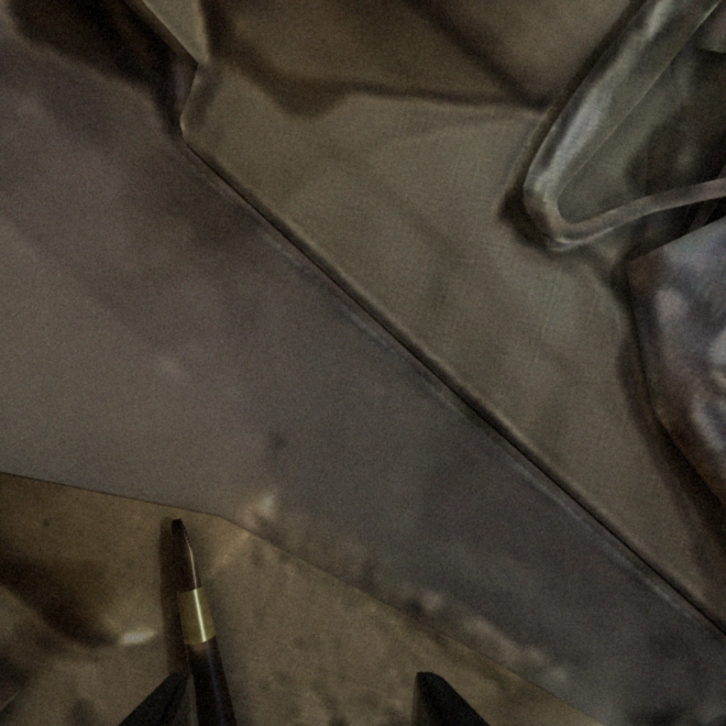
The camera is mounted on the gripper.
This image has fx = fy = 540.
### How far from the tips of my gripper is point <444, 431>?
10.2 centimeters

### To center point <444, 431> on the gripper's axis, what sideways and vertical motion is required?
right 4.4 centimeters, then up 1.8 centimeters

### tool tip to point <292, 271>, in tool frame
left 0.3 centimeters, then up 6.5 centimeters, then forward 10.6 centimeters

